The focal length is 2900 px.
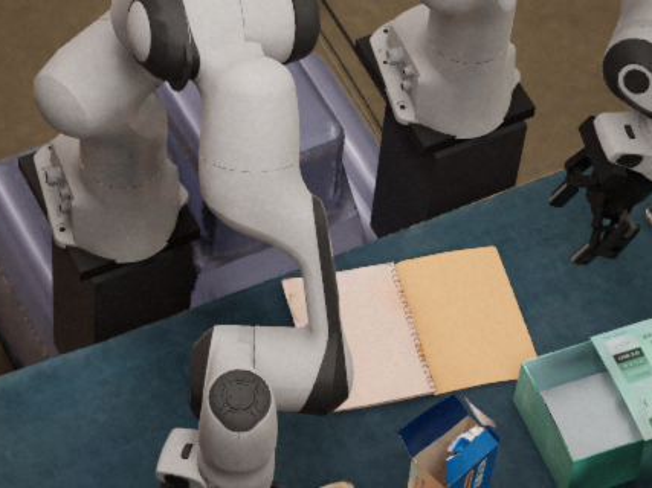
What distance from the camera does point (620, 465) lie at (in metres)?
3.565

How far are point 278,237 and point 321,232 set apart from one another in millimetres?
49

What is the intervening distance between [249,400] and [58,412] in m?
0.511

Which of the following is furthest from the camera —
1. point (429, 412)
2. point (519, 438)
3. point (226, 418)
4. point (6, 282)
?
point (6, 282)

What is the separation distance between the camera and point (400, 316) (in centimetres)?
372.1

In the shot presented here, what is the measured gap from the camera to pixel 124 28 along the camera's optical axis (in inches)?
131.67

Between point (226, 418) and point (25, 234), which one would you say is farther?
point (25, 234)

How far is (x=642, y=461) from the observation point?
11.705 feet

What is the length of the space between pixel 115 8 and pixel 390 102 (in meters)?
0.652

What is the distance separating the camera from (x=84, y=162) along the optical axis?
142.81 inches

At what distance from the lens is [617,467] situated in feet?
11.697

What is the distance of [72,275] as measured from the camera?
382.5 centimetres

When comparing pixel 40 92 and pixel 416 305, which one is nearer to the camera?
pixel 40 92

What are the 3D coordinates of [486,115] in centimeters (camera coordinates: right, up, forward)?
(21.4, 17.2, 387.1)

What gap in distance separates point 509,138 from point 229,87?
0.887 metres

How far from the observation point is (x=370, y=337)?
145.68 inches

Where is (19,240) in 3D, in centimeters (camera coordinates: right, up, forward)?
(-44.2, 0.6, 417.3)

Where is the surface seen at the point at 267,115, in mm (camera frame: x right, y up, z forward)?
(-62, 139, 3118)

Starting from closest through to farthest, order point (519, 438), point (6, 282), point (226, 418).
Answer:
1. point (226, 418)
2. point (519, 438)
3. point (6, 282)

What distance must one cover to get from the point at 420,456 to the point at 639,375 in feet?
1.162

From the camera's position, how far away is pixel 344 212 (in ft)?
13.139

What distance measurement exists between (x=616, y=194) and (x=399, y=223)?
0.608m
